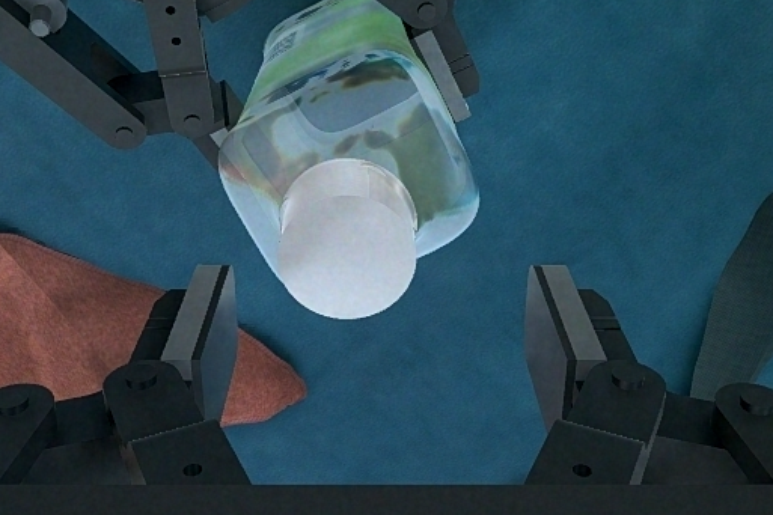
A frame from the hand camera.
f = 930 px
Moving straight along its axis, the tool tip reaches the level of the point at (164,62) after 6.7 centimeters.
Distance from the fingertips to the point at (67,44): 11.6 centimeters.
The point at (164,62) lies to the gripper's left.
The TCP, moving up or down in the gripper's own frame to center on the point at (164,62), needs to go 3.3 centimeters up.
